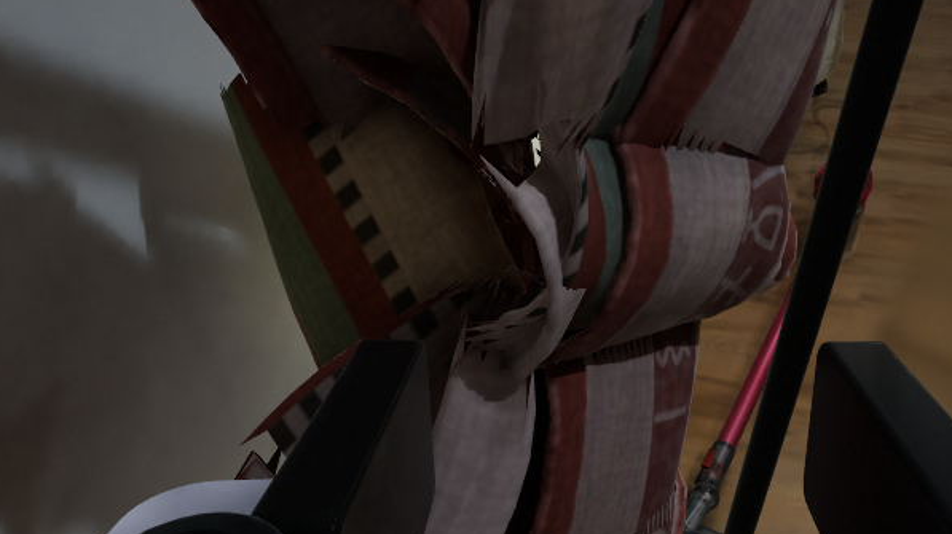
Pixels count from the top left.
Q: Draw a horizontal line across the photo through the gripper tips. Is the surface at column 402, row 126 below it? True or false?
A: False.
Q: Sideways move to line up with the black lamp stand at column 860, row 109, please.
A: Around 11.2 cm to the right.
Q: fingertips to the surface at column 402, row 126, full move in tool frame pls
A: Using the gripper's own axes, the move from the fingertips to the surface at column 402, row 126 is 4.6 cm to the left, 2.0 cm up and 10.5 cm forward.
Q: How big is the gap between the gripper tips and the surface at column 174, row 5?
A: The fingertips are 21.7 cm from the surface at column 174, row 5.
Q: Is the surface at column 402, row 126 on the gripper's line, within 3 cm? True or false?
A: False
